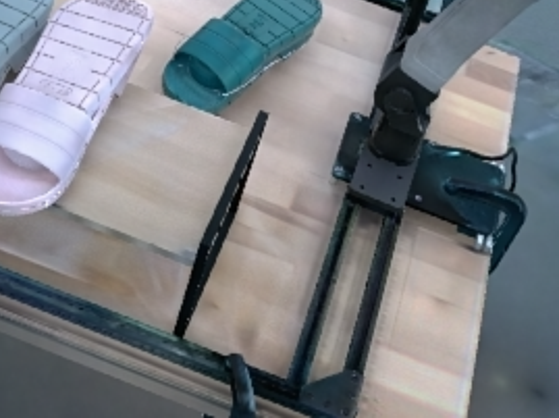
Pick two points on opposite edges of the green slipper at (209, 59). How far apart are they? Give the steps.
Physical span ≈ 10.6 cm
Edge pixels: (188, 35), (241, 94)
Span in pixels = √((241 - 188)² + (94 - 35)²) = 79 px
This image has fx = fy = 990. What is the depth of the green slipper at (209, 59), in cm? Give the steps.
Depth = focal length × physical span / span in pixels = 990 × 10.6 / 79 = 132.8 cm
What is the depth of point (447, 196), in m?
1.25
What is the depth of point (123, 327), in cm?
102.5
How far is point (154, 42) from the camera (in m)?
1.38
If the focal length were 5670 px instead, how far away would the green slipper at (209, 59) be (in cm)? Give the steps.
Depth = focal length × physical span / span in pixels = 5670 × 10.6 / 79 = 760.8 cm
